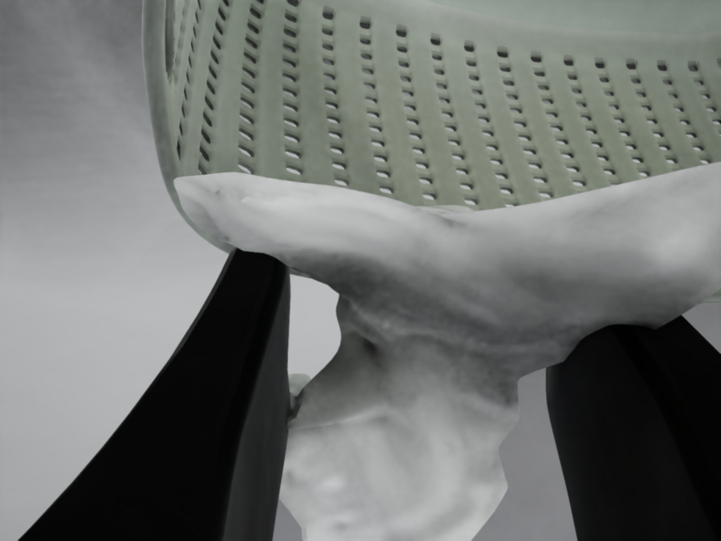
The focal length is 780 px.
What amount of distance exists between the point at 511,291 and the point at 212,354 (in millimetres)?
30

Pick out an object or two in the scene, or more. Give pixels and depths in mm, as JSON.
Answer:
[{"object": "white crumpled tissue", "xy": [387, 411], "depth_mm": 116}]

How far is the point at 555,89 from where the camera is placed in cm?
22.0

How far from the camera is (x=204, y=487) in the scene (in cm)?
6.1

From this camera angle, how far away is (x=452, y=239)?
2.59 inches

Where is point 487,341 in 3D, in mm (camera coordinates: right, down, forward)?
(14, 8, 87)

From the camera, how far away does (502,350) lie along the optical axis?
0.10 metres

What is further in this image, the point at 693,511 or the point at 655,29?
the point at 655,29

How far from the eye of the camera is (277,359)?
0.285 ft

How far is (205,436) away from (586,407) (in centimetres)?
4.4

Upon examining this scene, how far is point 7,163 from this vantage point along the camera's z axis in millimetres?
235

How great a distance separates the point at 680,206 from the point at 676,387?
0.02 meters

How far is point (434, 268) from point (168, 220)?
8.19 inches

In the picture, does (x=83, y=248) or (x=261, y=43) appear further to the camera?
(x=83, y=248)

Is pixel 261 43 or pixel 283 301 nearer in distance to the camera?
pixel 283 301

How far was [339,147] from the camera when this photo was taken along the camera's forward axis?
18.0 centimetres

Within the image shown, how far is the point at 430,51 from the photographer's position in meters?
0.21

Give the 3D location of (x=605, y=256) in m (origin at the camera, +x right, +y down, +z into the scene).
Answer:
(0.020, -0.001, 0.064)
